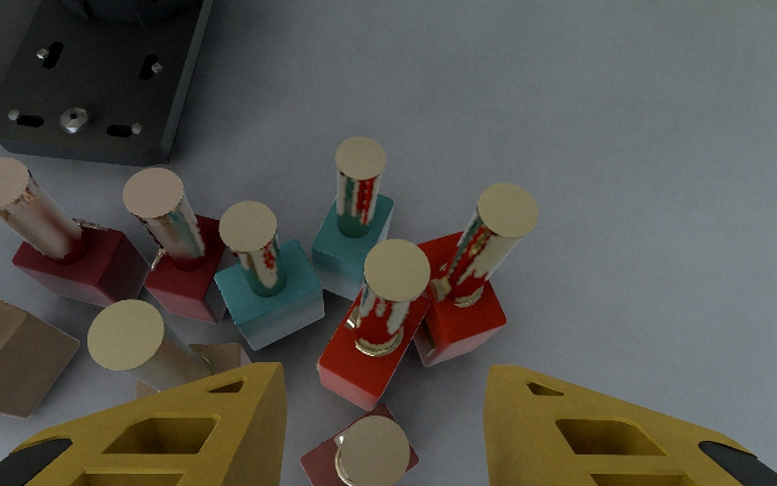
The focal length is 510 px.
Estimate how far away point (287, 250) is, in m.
0.177
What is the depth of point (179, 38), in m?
0.234
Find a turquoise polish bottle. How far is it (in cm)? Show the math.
Location: (284, 320)
Endpoints: (230, 314), (316, 273)
Apparent span = √((316 − 230)² + (314 − 273)²) = 95 px
Real span ≈ 3.1 cm
Distance = focal length × real span / apparent span = 510 × 3.1 / 95 = 16.6 cm
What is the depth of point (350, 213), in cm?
16.5
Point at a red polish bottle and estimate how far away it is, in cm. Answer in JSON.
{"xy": [344, 360], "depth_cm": 15.8}
